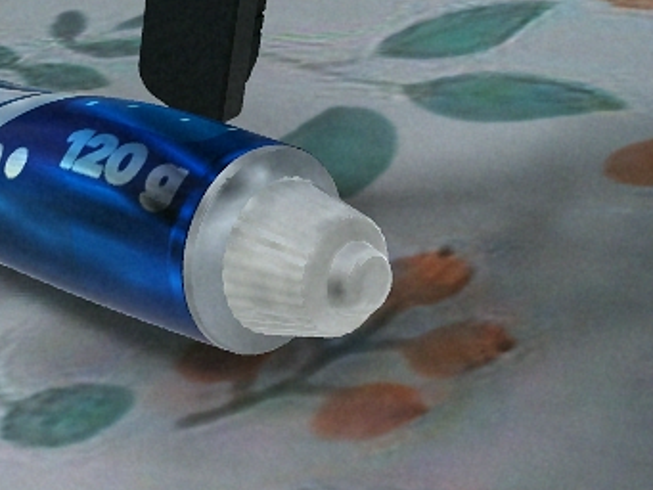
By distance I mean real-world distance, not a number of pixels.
Can you estimate how far pixel (198,255) is from pixel (140,263)?
14 mm
Are the camera and pixel (251,379) separated by more than 200 mm? (Y/N)
Y
Find the real distance, not the image one, between pixel (251,379) and pixel (295,305).
27 mm
What distance separates pixel (284,150) from the camera?
421 mm
How far is pixel (470,60) away from pixel (284,150)?
135 mm
please estimate depth for pixel (125,198)
424 mm
